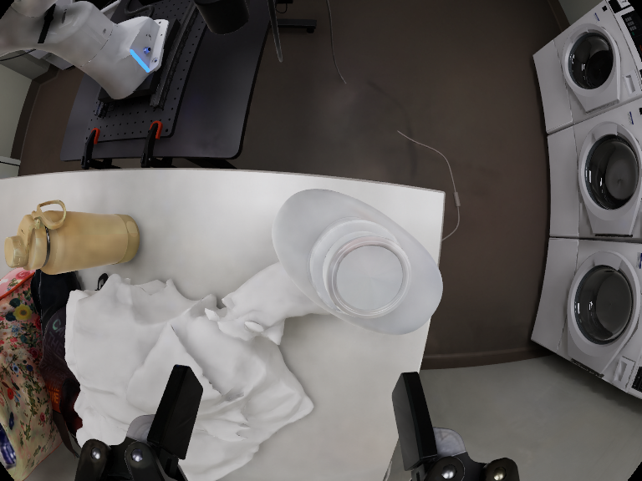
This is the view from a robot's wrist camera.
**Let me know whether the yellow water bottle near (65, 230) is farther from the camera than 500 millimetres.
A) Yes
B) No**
B) No

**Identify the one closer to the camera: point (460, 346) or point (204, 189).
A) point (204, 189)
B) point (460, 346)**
A) point (204, 189)

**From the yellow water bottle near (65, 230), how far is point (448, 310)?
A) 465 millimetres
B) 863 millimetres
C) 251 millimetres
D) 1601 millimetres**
D) 1601 millimetres

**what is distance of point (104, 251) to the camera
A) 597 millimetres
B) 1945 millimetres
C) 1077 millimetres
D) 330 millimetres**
D) 330 millimetres

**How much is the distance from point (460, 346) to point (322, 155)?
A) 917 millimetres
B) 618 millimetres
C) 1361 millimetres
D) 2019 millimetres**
C) 1361 millimetres

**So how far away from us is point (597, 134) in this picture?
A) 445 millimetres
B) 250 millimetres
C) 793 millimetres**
C) 793 millimetres

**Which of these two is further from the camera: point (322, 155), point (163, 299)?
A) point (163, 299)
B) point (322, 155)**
B) point (322, 155)

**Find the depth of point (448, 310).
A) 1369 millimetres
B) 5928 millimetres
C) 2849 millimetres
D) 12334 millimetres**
A) 1369 millimetres

